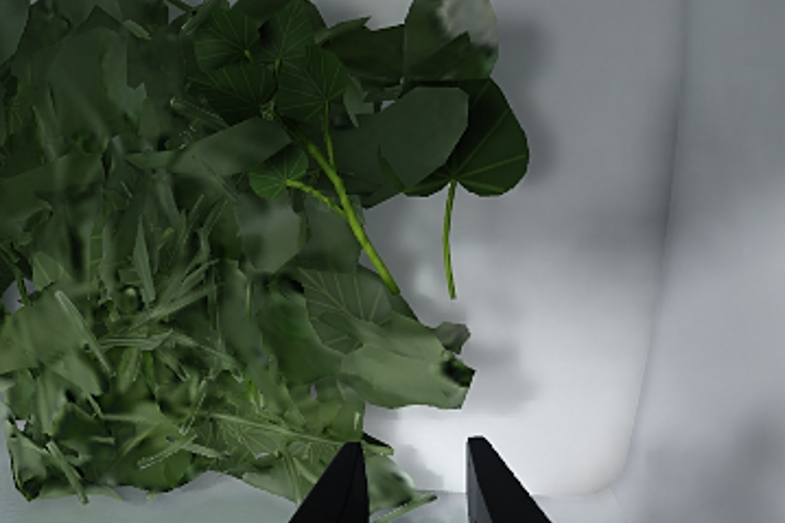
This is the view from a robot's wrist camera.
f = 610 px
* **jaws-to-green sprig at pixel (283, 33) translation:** Left 0.059 m, up 0.052 m and forward 0.226 m
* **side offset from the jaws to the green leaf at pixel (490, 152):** Right 0.042 m
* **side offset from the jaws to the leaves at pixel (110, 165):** Left 0.154 m
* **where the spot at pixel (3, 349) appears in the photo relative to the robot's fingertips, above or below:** Above
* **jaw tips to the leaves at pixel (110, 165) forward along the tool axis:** 0.210 m
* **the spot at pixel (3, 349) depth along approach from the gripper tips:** 0.225 m
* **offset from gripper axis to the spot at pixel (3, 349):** Left 0.284 m and down 0.137 m
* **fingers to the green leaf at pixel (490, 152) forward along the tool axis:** 0.204 m
